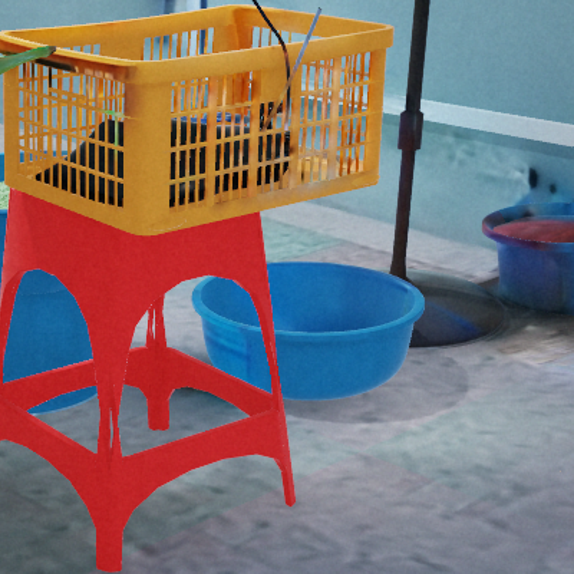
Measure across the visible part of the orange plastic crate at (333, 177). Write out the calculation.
Actual size ~ 50.1 cm
Opposite edges: (4, 142), (382, 96)
Size in the image = sqrt((382 - 4)**2 + (142 - 96)**2) = 381 px
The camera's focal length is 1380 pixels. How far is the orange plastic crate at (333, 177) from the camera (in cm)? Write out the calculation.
Depth = focal length * actual size / size in the image = 1380 * 50.1 / 381 = 181.5 cm
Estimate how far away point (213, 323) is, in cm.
230.4
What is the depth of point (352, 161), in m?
1.914
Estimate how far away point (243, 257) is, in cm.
183.1
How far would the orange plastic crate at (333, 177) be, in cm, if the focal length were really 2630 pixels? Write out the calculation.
Depth = focal length * actual size / size in the image = 2630 * 50.1 / 381 = 345.8 cm
